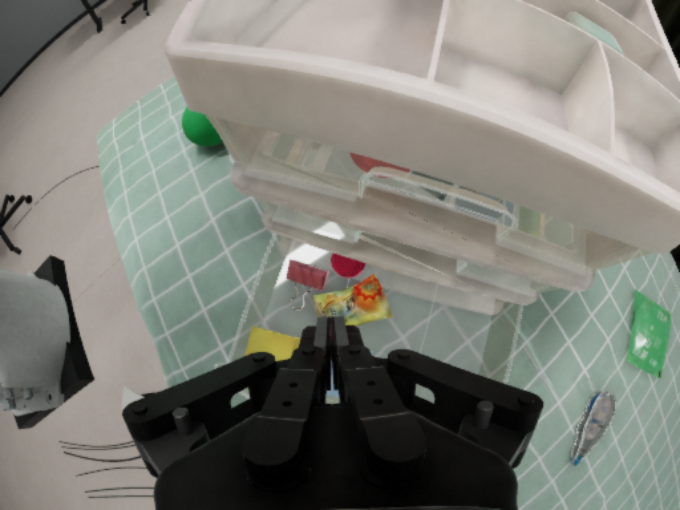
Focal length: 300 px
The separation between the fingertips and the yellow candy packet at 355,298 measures 94 millimeters.
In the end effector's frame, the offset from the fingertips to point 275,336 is 41 millimeters left, 28 millimeters down and 62 millimeters forward.
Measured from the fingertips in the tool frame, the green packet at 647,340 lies 380 millimeters right, 72 millimeters down and 43 millimeters forward.
